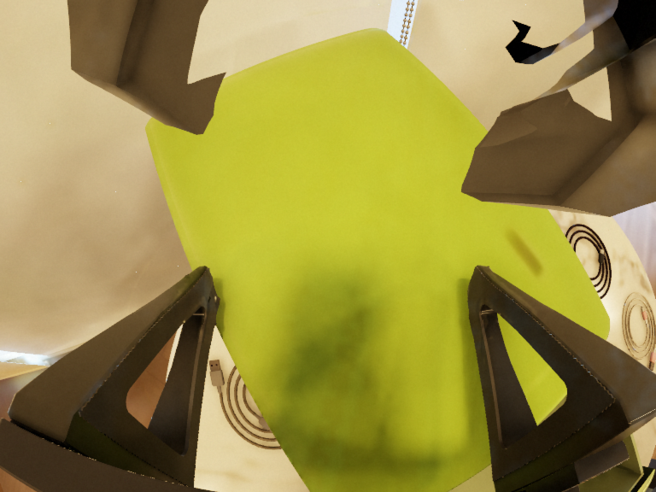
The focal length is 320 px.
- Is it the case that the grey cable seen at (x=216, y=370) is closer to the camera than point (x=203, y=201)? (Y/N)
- N
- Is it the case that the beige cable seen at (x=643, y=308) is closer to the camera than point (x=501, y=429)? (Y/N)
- N
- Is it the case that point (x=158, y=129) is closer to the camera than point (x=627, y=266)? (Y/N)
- Y
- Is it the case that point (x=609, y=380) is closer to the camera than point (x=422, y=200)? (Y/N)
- Y
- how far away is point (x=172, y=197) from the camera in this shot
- ~13.3 centimeters
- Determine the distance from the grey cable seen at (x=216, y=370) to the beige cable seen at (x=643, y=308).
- ~65.5 centimeters
